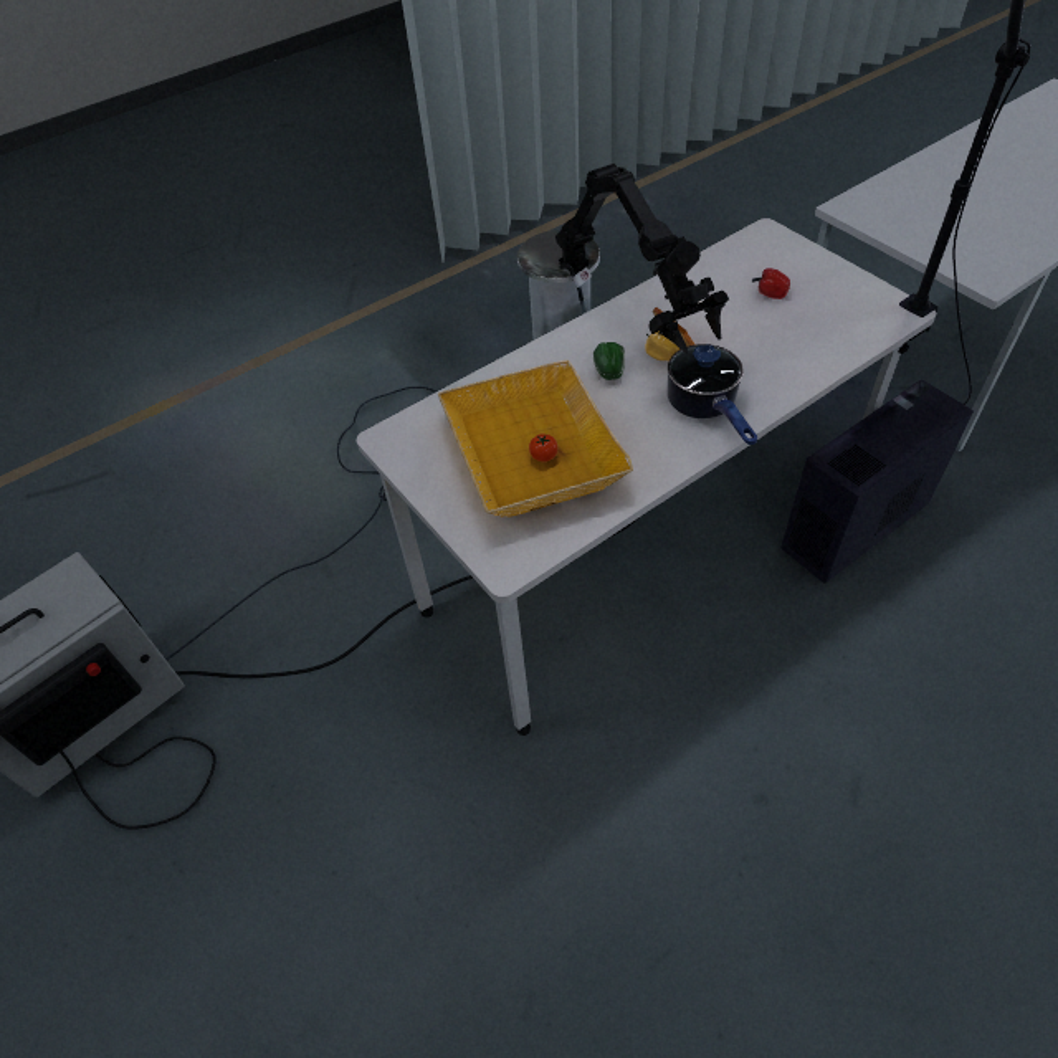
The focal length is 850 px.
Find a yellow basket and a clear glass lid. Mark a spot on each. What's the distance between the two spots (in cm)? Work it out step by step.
Yellow basket: pixel (594, 468), depth ≈ 189.3 cm
Clear glass lid: pixel (698, 372), depth ≈ 193.4 cm
Offset across the image ≈ 32.6 cm
Depth offset = 193.4 - 189.3 = 4.1 cm
Distance = √(offset across the image² + depth offset²) = √(32.6² + 4.1²) = 32.9 cm
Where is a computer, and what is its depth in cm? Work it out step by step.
Position in the image: (862, 496)
Edges: (780, 548), (965, 406)
Apparent size = √((965 - 780)² + (548 - 406)²) = 233 px
Real size ≈ 65.1 cm
Depth = focal length × real size / apparent size = 850 × 65.1 / 233 = 237.5 cm
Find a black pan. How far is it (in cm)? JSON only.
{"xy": [686, 407], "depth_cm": 196.6}
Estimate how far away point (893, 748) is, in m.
2.245
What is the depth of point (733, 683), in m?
2.387
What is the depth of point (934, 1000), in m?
1.880
